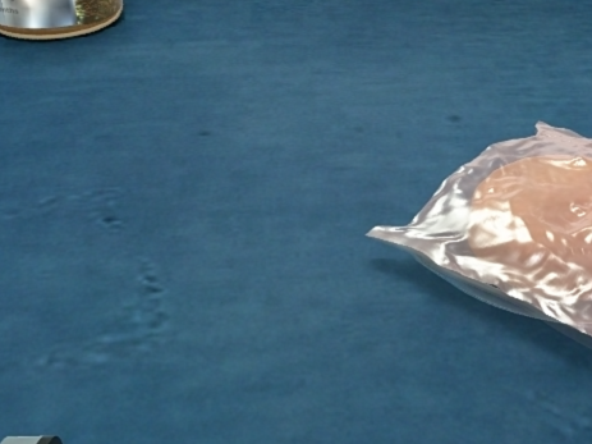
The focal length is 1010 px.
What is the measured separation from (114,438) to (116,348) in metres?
0.043

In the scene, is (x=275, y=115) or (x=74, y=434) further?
(x=275, y=115)

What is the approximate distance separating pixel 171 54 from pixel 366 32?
0.111 metres

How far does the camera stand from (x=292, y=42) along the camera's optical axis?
0.569m

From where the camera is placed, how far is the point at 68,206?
0.417 meters

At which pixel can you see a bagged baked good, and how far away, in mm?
(508, 236), 337 mm

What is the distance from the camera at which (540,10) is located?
1.988ft

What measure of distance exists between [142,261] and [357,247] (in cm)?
8.0

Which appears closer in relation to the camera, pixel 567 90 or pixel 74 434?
pixel 74 434

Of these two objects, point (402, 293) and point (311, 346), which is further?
point (402, 293)

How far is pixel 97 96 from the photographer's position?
1.679 ft

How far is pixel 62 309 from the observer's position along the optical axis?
13.99 inches

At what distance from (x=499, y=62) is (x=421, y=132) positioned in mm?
98

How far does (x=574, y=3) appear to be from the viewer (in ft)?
2.023

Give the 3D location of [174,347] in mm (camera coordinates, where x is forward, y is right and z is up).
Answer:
(334, -39, -41)

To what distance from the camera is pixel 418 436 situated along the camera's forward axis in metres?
0.292

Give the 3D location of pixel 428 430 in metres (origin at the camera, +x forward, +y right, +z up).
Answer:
(0.294, 0.039, -0.061)

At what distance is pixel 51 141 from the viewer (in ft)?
1.540
